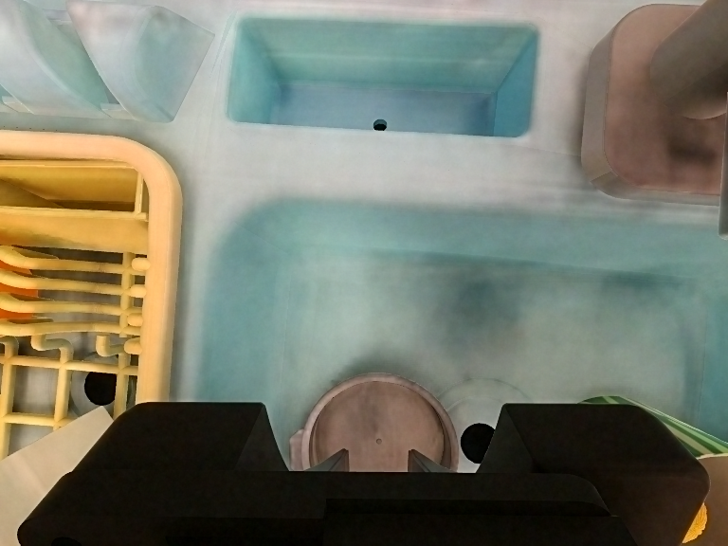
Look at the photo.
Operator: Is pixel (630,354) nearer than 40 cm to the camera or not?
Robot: Yes
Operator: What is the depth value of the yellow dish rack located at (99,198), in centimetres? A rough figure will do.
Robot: Around 15 cm.
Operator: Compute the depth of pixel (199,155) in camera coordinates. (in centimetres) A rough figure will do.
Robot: Roughly 12 cm.
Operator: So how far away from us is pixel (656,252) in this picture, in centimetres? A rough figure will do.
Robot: Depth: 14 cm.
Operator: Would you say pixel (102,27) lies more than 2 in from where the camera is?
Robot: Yes
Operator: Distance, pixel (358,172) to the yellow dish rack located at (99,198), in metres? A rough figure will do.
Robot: It's about 0.11 m.
